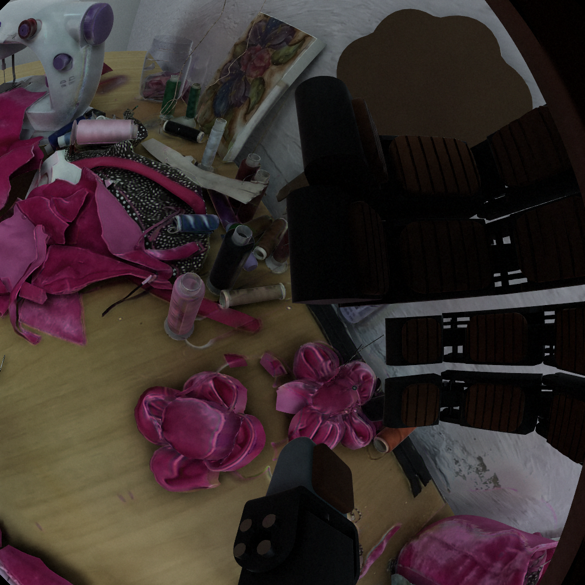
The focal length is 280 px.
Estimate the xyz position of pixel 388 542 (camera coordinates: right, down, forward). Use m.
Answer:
(0.083, 0.215, 0.162)

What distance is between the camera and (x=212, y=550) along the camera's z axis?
12.0cm

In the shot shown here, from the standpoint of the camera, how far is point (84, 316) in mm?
161

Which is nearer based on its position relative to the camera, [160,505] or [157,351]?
[160,505]

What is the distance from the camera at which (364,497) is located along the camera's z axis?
0.179 m

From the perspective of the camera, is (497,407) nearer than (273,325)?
Yes

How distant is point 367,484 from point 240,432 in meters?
0.122

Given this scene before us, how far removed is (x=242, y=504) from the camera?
0.146 metres

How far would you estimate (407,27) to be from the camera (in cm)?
12.7

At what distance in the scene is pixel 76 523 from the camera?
9.1 centimetres

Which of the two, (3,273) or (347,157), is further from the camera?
(3,273)

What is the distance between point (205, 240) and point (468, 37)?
25.2cm

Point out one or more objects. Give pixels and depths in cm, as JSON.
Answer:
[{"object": "pink fabric flower", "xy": [190, 452], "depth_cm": 14.1}, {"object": "pale pink thread spool", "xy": [112, 133], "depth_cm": 18.5}, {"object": "long pale strip", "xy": [215, 182], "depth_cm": 24.0}]

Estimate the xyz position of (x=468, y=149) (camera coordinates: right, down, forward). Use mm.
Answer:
(49, -40, 60)

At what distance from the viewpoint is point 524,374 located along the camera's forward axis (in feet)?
0.261

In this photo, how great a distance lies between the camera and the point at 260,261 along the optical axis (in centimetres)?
25.4

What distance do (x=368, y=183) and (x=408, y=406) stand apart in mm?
84

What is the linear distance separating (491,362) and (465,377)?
0.50 inches
